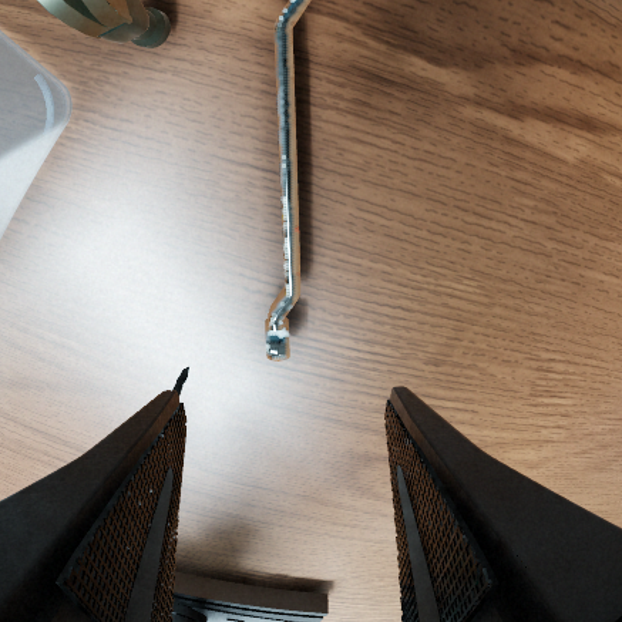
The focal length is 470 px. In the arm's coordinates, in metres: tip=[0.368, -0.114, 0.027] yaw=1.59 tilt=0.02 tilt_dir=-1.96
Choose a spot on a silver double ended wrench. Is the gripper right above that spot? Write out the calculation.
Silver double ended wrench: at (283, 57)
Going straight down, the gripper lands at: (290, 251)
Gap right in the image: about -0.001 m
Gap up in the image: about 0.071 m
Image right, in the arm's axes = (cos(yaw), sin(yaw)) = (cos(1.59), sin(1.59)) = (-0.019, 1.000)
Image up, in the arm's axes = (-sin(yaw), cos(yaw)) = (-1.000, -0.019)
Move = gap right * image right + gap up * image up = -0.001 * (-0.019, 1.000) + 0.071 * (-1.000, -0.019) = (-0.071, -0.002) m
Goal = tip + move = (0.368, -0.114) + (-0.071, -0.002) = (0.297, -0.116) m
Length of the move = sqrt((-0.071)^2 + (-0.002)^2) = 0.071 m
Lined up (within 0.02 m)? 0.071 >= 0.02, so no
